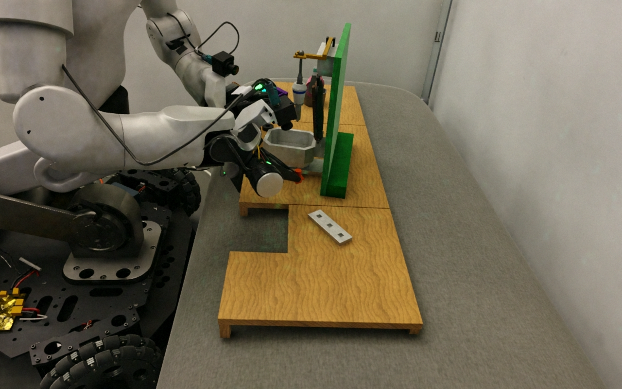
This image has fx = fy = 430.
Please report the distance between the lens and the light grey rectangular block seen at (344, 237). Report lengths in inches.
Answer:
Around 24.8 inches.
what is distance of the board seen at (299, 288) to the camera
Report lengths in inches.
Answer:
21.8 inches from the camera.
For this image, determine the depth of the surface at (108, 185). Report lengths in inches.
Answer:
Its depth is about 33.5 inches.
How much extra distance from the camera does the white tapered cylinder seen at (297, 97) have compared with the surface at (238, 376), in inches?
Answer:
Estimated 5.8 inches.
